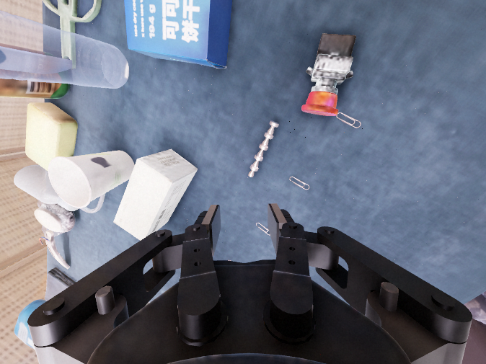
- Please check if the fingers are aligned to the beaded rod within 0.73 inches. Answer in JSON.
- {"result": false}
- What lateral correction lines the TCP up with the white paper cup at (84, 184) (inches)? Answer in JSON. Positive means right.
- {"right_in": -9.8}
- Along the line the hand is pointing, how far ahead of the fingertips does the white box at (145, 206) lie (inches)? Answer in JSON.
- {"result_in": 4.2}
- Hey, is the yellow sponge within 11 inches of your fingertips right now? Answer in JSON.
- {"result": false}
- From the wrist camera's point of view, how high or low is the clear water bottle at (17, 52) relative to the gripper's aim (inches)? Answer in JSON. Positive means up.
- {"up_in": 5.3}
